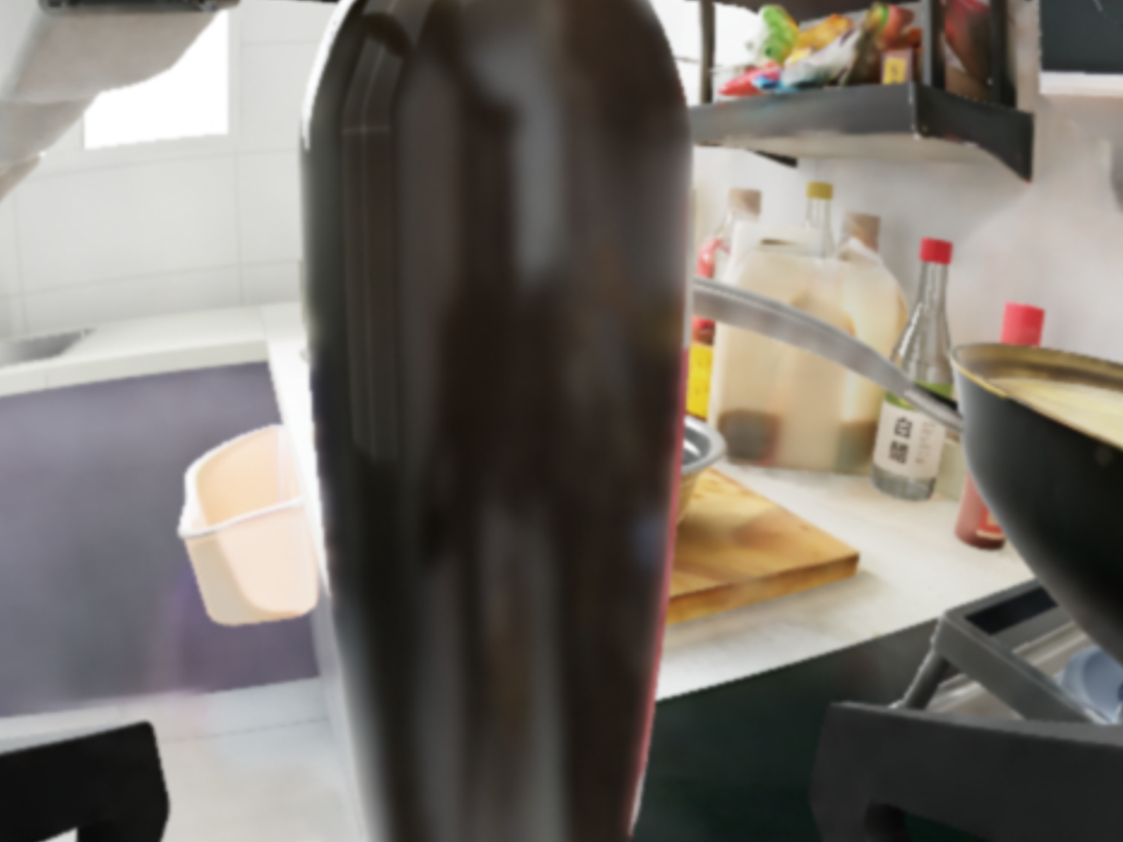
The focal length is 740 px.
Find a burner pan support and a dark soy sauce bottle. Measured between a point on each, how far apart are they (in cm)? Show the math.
Burner pan support: at (989, 665), depth: about 24.9 cm
Dark soy sauce bottle: at (557, 142), depth: about 8.1 cm
Offset in the image plane: about 22.5 cm
Depth offset = 24.9 - 8.1 = 16.8 cm
Total distance = sqrt(offset in the image plane^2 + depth offset^2) = sqrt(22.5^2 + 16.8^2) = 28.1 cm
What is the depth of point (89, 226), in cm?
160.3
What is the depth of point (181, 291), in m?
1.752
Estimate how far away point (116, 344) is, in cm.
135.6
